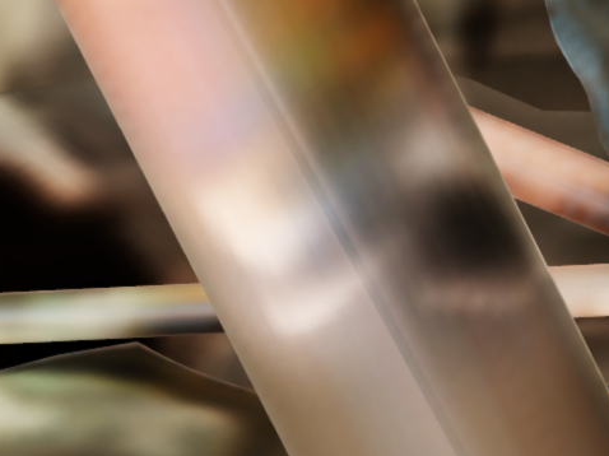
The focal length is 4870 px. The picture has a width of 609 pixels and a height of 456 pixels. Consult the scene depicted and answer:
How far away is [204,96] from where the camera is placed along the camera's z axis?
536 millimetres

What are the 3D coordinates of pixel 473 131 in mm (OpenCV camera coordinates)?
(19, -11, 550)

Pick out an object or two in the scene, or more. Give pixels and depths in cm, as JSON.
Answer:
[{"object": "rusty pipe", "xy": [354, 175], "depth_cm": 53.7}, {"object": "metal rod", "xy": [195, 307], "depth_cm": 68.5}]

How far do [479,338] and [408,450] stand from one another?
0.015 metres

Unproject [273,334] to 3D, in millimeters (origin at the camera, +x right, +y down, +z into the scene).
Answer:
(-3, 12, 546)

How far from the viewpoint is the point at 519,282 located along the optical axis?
54.8 cm

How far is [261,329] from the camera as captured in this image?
1.794ft

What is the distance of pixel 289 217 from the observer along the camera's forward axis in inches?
21.19

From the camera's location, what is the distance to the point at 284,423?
1.819 feet

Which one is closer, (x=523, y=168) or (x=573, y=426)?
(x=573, y=426)

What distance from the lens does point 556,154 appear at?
69.8 centimetres

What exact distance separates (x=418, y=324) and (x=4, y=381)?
0.165m

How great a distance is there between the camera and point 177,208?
547 millimetres

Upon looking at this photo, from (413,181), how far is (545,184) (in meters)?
0.158

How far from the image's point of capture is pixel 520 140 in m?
0.699

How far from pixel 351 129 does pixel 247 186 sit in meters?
0.013
